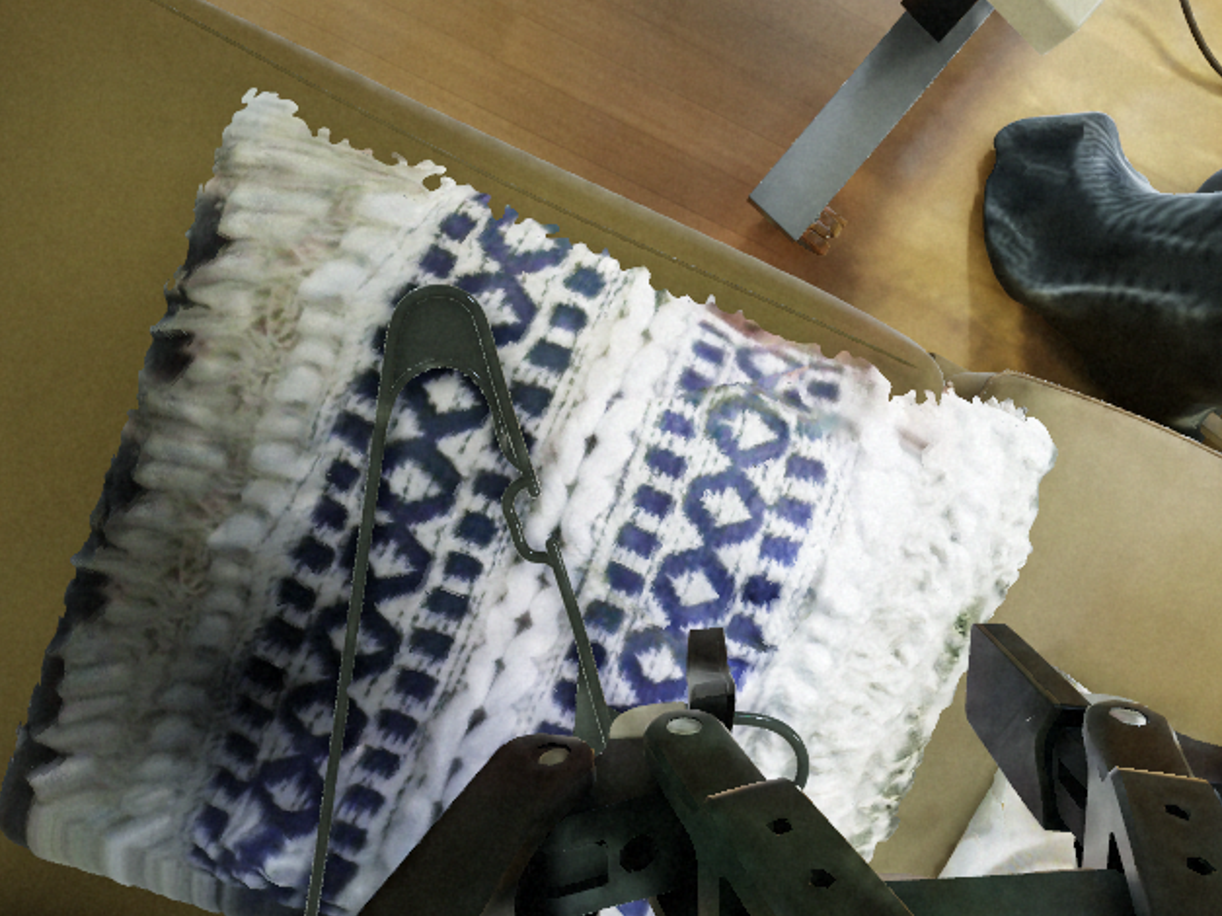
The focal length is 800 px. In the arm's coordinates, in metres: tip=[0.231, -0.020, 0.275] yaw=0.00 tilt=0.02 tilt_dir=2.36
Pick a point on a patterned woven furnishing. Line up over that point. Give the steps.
Patterned woven furnishing: at (663, 527)
Spot straight below the gripper: (756, 476)
Offset right in the image ~ -0.045 m
Offset up in the image ~ -0.024 m
Image right, in the arm's axes = (cos(yaw), sin(yaw)) = (cos(0.00), sin(0.00)) = (1.000, 0.000)
Image up, in the arm's axes = (-sin(yaw), cos(yaw)) = (0.000, 1.000)
Move = offset right * image right + offset up * image up = -0.045 * (1.000, 0.000) + (-0.024) * (0.000, 1.000) = (-0.045, -0.024) m
New position = tip + move = (0.231, -0.020) + (-0.045, -0.024) = (0.186, -0.044) m
Distance to move = sqrt((-0.045)**2 + (-0.024)**2) = 0.051 m
Already lined up (within 0.02 m)? 0.051 >= 0.02, so no
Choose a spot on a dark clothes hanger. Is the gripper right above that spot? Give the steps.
Dark clothes hanger: at (427, 318)
Spot straight below the gripper: (756, 476)
Offset right in the image ~ -0.152 m
Offset up in the image ~ 0.076 m
Image right, in the arm's axes = (cos(yaw), sin(yaw)) = (cos(0.00), sin(0.00)) = (1.000, 0.000)
Image up, in the arm's axes = (-sin(yaw), cos(yaw)) = (0.000, 1.000)
Move = offset right * image right + offset up * image up = -0.152 * (1.000, 0.000) + 0.076 * (0.000, 1.000) = (-0.152, 0.076) m
New position = tip + move = (0.231, -0.020) + (-0.152, 0.076) = (0.079, 0.056) m
Distance to move = sqrt((-0.152)**2 + 0.076**2) = 0.170 m
Lined up (within 0.02 m)? 0.170 >= 0.02, so no
